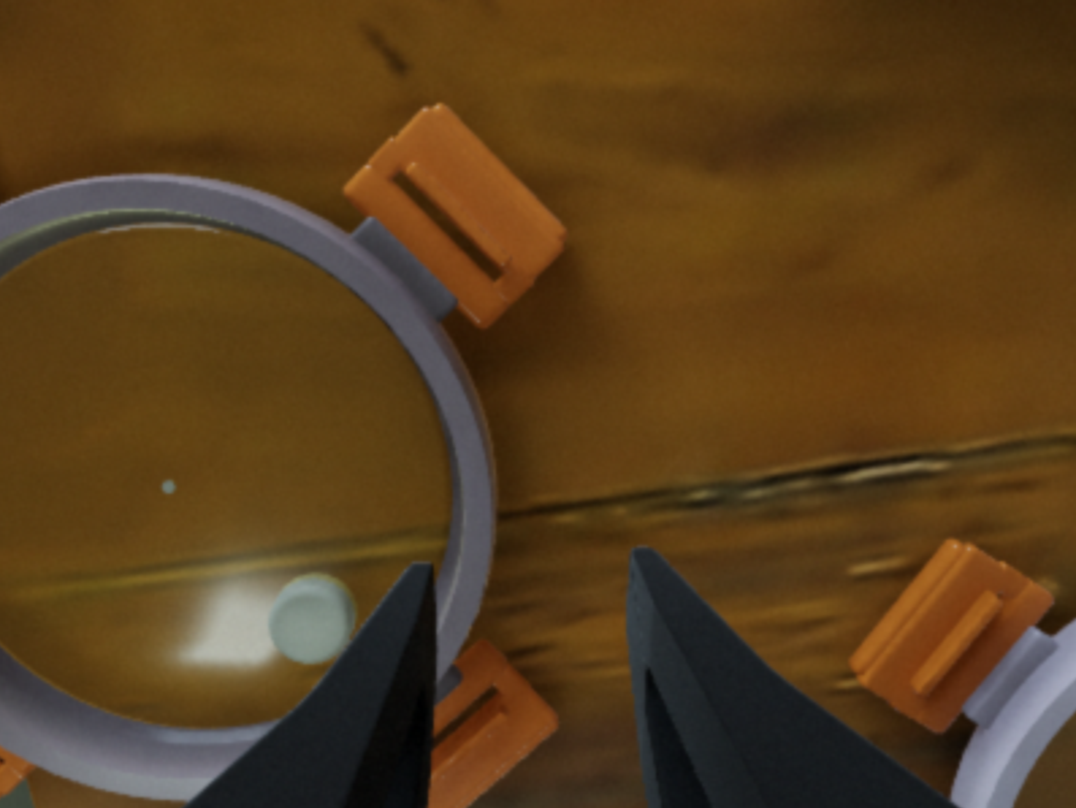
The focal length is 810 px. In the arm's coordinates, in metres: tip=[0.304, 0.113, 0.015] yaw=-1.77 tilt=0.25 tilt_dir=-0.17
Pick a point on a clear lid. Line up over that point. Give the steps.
Clear lid: at (139, 551)
Going straight down, the gripper lands at: (526, 464)
Error right in the picture ≈ -0.074 m
Error up in the picture ≈ -0.014 m
Picture right, in the arm's axes = (cos(yaw), sin(yaw)) = (cos(-1.77), sin(-1.77)) = (-0.198, -0.980)
Picture up, in the arm's axes = (-sin(yaw), cos(yaw)) = (0.980, -0.198)
Move = error right · picture right + error up · picture up = -0.074 · (-0.198, -0.980) + (-0.014) · (0.980, -0.198) = (0.001, 0.075) m
New position = tip + move = (0.304, 0.113) + (0.001, 0.075) = (0.305, 0.188) m
Length of the move = √(0.001² + 0.075²) = 0.075 m
Lined up before the move (within 0.02 m)? 0.075 ≥ 0.02, so no
